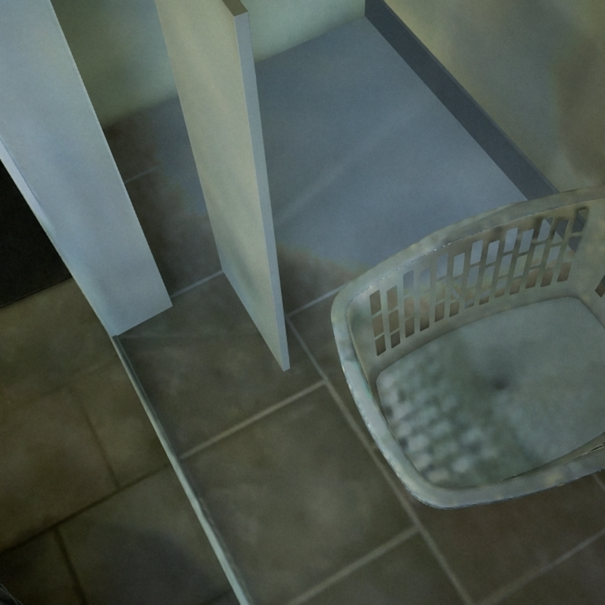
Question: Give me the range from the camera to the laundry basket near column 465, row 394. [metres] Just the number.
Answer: 1.32

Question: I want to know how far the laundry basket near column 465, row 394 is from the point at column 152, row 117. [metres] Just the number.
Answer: 0.93

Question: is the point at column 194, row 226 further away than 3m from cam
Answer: Nope

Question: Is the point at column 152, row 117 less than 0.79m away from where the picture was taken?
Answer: Nope

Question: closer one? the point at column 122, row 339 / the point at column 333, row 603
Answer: point at column 333, row 603

